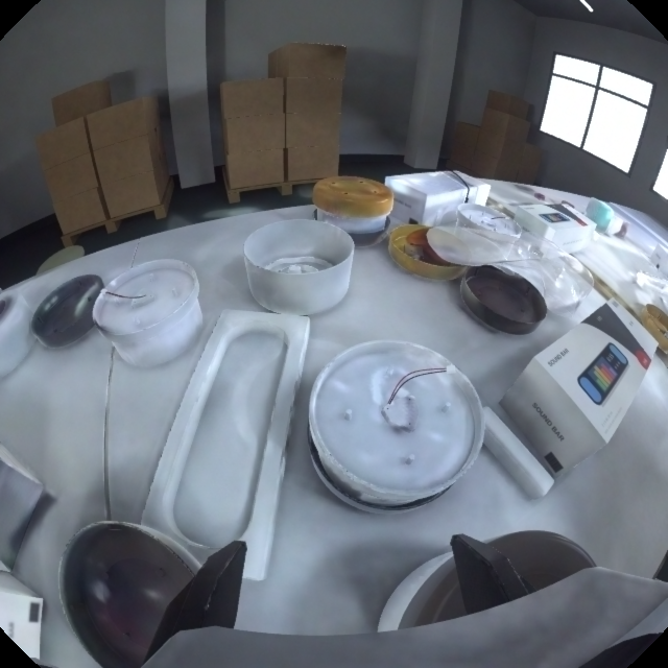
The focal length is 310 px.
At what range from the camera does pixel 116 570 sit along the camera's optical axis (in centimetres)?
17.6

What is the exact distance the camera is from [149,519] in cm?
22.1

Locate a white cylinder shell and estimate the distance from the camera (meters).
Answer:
(395, 602), 0.179 meters

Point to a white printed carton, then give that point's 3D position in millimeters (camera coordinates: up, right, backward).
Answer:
[581,414], at (-87, 268, -247)

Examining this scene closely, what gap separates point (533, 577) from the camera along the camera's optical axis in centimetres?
13.0

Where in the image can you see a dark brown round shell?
(493, 305)

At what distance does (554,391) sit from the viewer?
0.915 ft

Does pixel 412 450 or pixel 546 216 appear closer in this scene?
pixel 412 450

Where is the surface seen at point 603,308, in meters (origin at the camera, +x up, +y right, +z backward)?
(0.044, 0.468, -0.385)

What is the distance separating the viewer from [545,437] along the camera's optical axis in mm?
300

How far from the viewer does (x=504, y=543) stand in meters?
0.150

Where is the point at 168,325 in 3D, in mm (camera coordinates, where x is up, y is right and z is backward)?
(11, -209, -349)

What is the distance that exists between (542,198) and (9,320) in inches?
70.73

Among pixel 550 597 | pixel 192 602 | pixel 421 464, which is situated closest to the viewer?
pixel 550 597

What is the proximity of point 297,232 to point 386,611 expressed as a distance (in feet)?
1.837

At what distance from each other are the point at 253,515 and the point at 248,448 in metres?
0.082

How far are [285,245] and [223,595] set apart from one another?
542 millimetres

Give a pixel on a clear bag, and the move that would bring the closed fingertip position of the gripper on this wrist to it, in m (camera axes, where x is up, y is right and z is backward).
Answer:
(501,253), offset (0.235, 0.305, -0.400)

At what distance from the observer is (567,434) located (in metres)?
0.268

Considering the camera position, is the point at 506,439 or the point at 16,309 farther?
the point at 16,309

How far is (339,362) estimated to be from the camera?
0.315 metres
